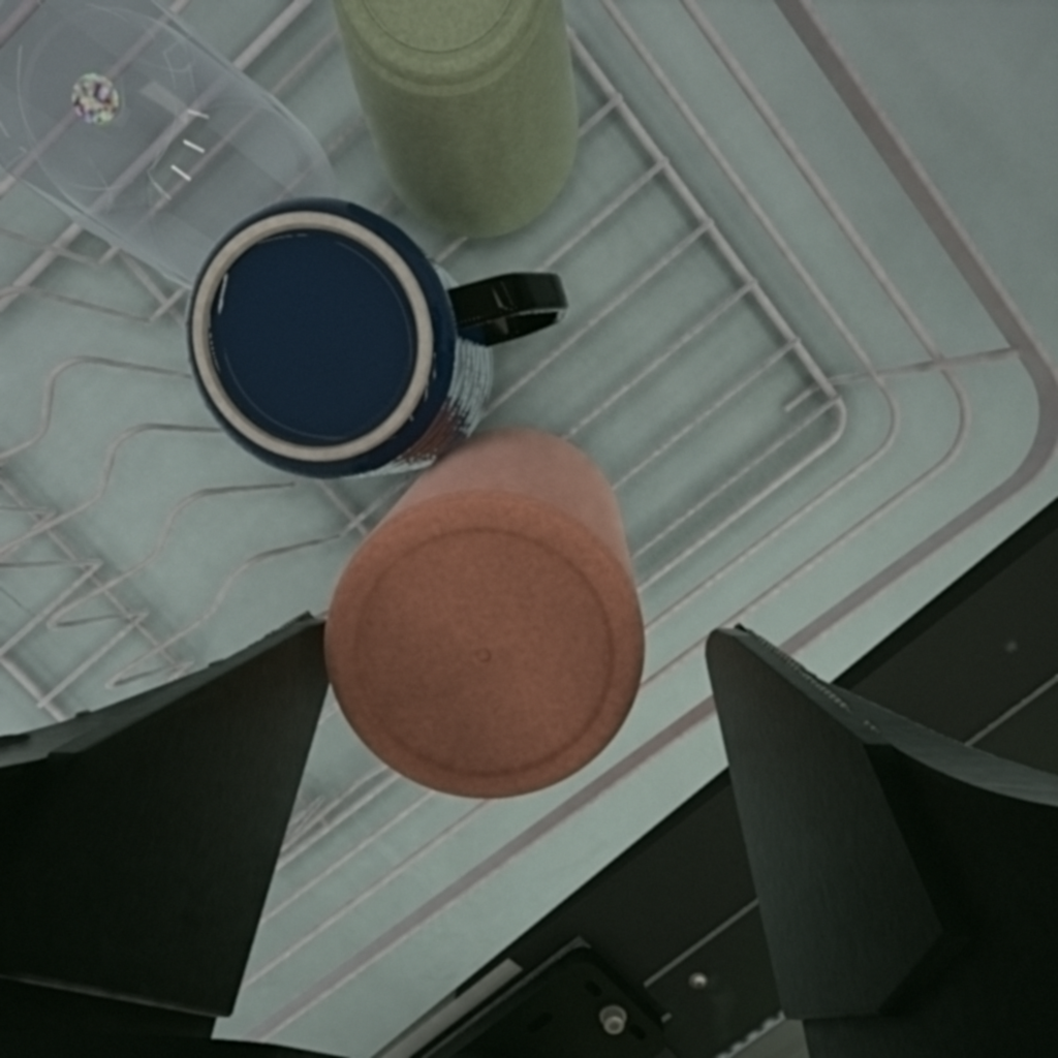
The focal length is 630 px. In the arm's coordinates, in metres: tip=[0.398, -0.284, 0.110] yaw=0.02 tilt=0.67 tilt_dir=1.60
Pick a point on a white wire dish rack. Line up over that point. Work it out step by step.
White wire dish rack: pixel (814, 33)
Spot straight below the gripper: (520, 594)
Gap right in the picture ≈ 0.072 m
Gap up in the picture ≈ 0.140 m
Picture right, in the arm's axes = (cos(yaw), sin(yaw)) = (cos(0.02), sin(0.02)) = (1.000, 0.020)
Picture up, in the arm's axes = (-sin(yaw), cos(yaw)) = (-0.020, 1.000)
Move = gap right × picture right + gap up × picture up = 0.072 × (1.000, 0.020) + 0.140 × (-0.020, 1.000) = (0.069, 0.141) m
New position = tip + move = (0.398, -0.284) + (0.069, 0.141) = (0.467, -0.143) m
Distance to move = √(0.069² + 0.141²) = 0.157 m
Lined up before the move (within 0.02 m)? 0.157 ≥ 0.02, so no
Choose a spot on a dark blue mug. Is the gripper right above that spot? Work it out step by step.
Dark blue mug: pixel (392, 353)
Spot straight below the gripper: (520, 594)
Gap right in the picture ≈ -0.040 m
Gap up in the picture ≈ 0.060 m
Picture right, in the arm's axes = (cos(yaw), sin(yaw)) = (cos(0.02), sin(0.02)) = (1.000, 0.020)
Picture up, in the arm's axes = (-sin(yaw), cos(yaw)) = (-0.020, 1.000)
Move = gap right × picture right + gap up × picture up = -0.040 × (1.000, 0.020) + 0.060 × (-0.020, 1.000) = (-0.041, 0.059) m
New position = tip + move = (0.398, -0.284) + (-0.041, 0.059) = (0.357, -0.225) m
Distance to move = √((-0.041)² + 0.059²) = 0.072 m
Lined up (within 0.02 m)? 0.072 ≥ 0.02, so no
